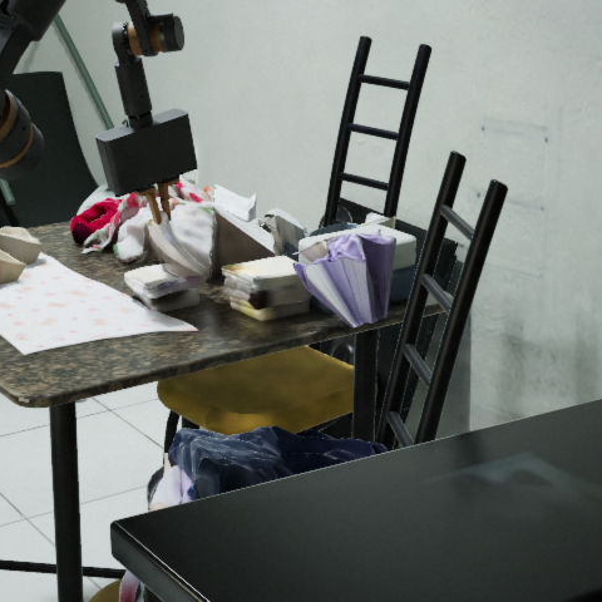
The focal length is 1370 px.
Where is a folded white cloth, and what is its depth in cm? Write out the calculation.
Pixel: (267, 300)
Edge pixels: (223, 291), (307, 299)
Size in pixels = sqrt((307 - 223)^2 + (299 - 291)^2) = 84 px
Actual size ≈ 13.1 cm
Distance from the camera = focal length * actual size / size in pixels = 1370 * 13.1 / 84 = 213.7 cm
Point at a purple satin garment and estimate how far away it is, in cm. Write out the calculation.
Pixel: (344, 264)
Edge pixels: (342, 234), (353, 327)
Size in pixels = sqrt((353 - 342)^2 + (327 - 234)^2) = 94 px
Actual size ≈ 14.2 cm
Distance from the camera = focal length * actual size / size in pixels = 1370 * 14.2 / 94 = 207.0 cm
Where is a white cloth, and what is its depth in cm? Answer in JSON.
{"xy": [128, 247], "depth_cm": 234.2}
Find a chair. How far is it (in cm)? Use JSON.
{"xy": [460, 312], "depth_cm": 157.8}
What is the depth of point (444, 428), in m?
3.16
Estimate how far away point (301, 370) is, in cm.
262.0
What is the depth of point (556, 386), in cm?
282.7
